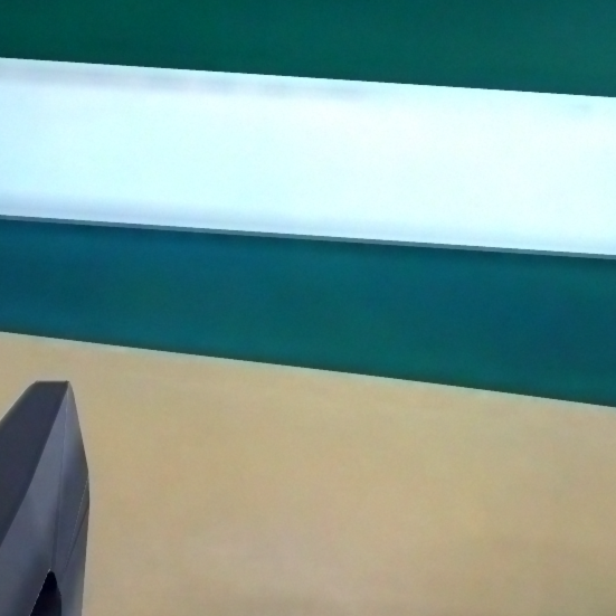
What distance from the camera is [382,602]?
26.7 centimetres

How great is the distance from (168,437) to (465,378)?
6.2 cm

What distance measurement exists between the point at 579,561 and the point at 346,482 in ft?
0.160

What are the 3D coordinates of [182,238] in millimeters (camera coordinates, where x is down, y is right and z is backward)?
(-15, -27, -291)

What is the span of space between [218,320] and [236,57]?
6.2 cm

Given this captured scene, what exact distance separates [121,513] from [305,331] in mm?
53

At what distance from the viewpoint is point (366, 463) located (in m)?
0.275

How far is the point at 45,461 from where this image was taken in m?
0.098

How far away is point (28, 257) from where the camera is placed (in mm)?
290

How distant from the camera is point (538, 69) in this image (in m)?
0.304

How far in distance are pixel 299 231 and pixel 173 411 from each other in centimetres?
4.6

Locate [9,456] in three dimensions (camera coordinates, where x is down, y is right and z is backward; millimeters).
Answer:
(10, -21, -96)

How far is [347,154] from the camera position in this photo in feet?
0.961

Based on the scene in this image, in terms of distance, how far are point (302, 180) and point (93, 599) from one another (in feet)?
0.318

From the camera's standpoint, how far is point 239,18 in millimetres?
308

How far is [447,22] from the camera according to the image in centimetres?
30.8

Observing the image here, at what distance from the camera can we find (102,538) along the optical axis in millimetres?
271

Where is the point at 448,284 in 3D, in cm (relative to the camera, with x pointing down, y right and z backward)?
(-0.5, 3.0, -28.8)
